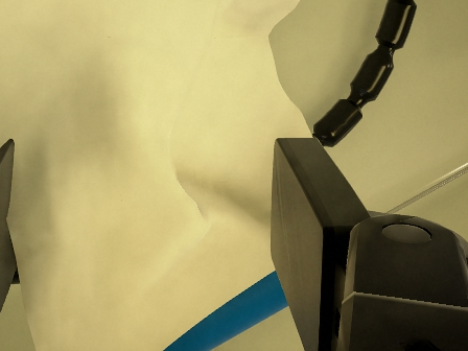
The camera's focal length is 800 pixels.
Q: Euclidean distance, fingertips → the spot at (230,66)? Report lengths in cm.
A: 8.6
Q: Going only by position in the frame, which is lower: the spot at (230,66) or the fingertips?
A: the fingertips
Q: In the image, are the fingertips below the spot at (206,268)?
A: no
